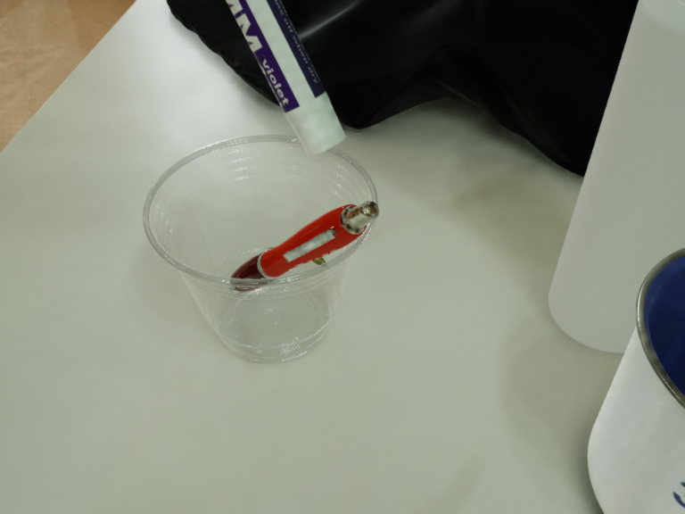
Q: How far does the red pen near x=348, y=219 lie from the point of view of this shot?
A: 21.9 centimeters.
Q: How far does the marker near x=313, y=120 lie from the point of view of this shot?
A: 23.5 centimeters.
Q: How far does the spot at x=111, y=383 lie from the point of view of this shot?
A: 29.8 centimeters.
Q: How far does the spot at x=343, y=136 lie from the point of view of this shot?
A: 24.2 centimeters.
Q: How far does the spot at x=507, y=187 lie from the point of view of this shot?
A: 40.0 centimeters.
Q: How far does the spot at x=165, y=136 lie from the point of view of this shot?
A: 44.1 centimeters.
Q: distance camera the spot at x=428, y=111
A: 46.2 centimeters.
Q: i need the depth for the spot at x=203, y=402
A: 29.1 centimeters.
